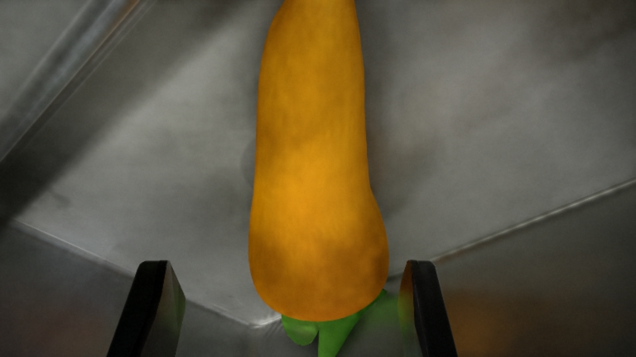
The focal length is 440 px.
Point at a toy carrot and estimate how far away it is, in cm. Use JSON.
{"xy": [310, 202], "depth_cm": 10.4}
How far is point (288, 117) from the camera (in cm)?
9.4
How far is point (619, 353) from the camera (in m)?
0.130
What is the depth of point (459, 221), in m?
0.163
